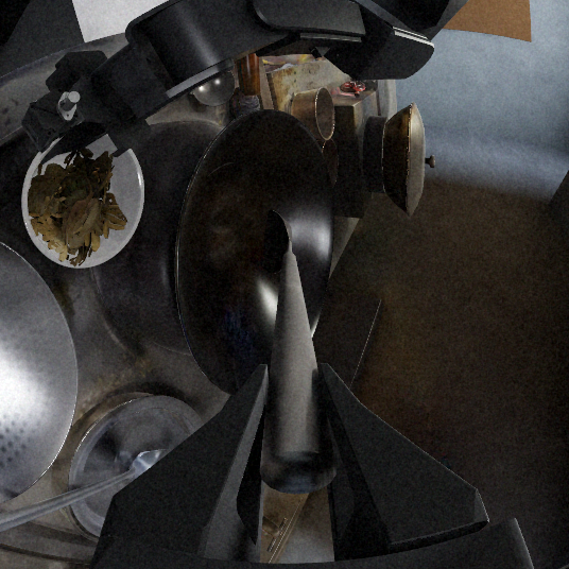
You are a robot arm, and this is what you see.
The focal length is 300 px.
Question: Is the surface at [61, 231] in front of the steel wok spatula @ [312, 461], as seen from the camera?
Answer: no

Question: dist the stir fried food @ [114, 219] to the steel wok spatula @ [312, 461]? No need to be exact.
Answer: 0.33 m

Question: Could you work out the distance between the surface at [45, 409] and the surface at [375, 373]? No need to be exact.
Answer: 0.76 m

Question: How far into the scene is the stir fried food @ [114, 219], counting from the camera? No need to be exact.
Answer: 0.30 m

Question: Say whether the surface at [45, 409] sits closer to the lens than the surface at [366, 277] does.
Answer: yes

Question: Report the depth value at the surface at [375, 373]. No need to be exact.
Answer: 0.78 m

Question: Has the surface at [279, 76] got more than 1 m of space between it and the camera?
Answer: no

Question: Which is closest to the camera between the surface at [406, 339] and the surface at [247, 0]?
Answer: the surface at [247, 0]

